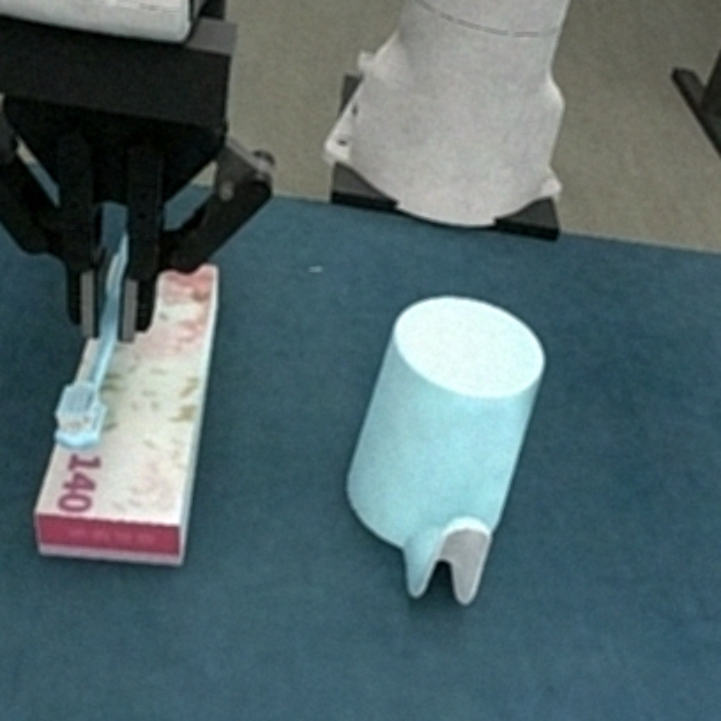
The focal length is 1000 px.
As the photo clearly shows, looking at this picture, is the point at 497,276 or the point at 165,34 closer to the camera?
the point at 165,34

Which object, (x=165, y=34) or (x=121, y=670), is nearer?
(x=165, y=34)

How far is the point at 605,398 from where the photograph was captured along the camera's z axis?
604 millimetres

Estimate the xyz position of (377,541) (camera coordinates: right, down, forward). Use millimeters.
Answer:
(9, 88, 491)

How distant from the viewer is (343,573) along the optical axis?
1.551 ft

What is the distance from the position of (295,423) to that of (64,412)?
0.167 metres

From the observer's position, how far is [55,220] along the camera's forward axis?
1.408 feet

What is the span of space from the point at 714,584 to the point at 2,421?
0.367 meters

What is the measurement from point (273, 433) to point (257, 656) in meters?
0.134

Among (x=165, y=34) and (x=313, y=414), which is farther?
(x=313, y=414)

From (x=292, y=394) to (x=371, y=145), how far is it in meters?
0.244

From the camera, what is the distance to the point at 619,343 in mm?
651

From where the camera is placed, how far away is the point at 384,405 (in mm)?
461

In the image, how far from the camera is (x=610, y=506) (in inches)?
21.05

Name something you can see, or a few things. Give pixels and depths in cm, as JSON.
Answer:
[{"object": "light blue toothbrush", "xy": [82, 410], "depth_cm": 40.0}, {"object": "light blue cup", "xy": [458, 428], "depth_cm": 44.0}]

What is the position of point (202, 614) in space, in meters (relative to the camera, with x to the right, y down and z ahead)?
(-0.068, 0.109, 0.444)

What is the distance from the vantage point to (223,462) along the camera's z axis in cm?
51.4

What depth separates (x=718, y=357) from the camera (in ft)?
2.157
